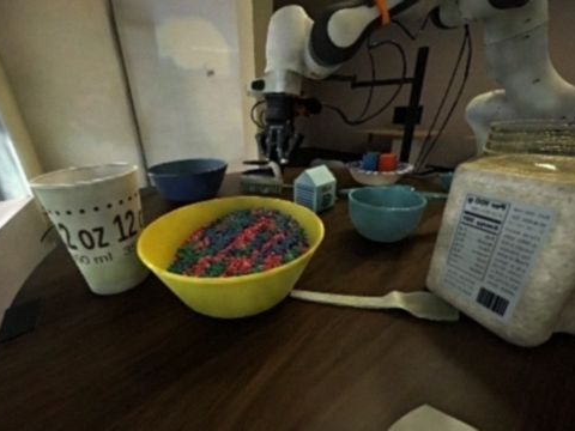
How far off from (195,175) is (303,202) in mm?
208

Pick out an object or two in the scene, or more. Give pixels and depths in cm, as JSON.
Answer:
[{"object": "clear container", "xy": [573, 258], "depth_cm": 17.2}, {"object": "white spoon", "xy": [441, 311], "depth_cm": 23.5}, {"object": "scrub brush", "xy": [266, 183], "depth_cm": 54.1}, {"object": "white box", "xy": [313, 186], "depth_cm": 41.0}, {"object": "teal measuring cup", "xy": [388, 204], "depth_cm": 38.9}, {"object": "dark blue bowl", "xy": [193, 178], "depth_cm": 45.5}]

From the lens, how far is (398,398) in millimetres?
165

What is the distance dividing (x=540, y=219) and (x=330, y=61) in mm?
460

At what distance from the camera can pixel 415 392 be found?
0.169m

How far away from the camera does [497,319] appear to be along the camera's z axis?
0.207 m

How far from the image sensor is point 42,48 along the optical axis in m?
1.214

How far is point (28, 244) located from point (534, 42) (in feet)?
6.118

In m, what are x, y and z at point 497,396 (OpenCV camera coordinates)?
(0.125, 0.111, 0.171)

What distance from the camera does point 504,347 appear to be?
20.5cm

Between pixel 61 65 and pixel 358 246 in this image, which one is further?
pixel 61 65

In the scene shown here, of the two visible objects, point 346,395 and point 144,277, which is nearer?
point 346,395

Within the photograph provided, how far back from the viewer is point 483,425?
0.510 feet

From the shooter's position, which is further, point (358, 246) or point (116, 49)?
point (116, 49)

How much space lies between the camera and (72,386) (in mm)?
152

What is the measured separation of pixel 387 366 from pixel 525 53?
0.857 metres

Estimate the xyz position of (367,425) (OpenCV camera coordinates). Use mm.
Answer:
(43, 120, 149)

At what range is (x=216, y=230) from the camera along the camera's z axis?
0.938 feet
